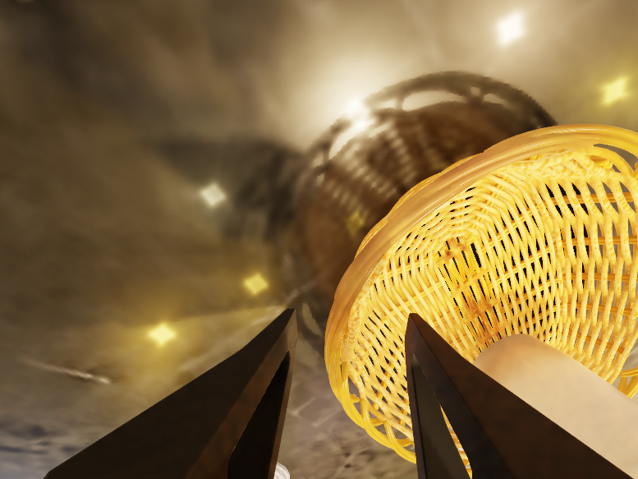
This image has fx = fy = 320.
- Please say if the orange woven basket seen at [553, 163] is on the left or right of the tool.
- right
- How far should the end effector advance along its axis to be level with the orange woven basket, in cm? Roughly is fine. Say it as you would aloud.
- one centimetre
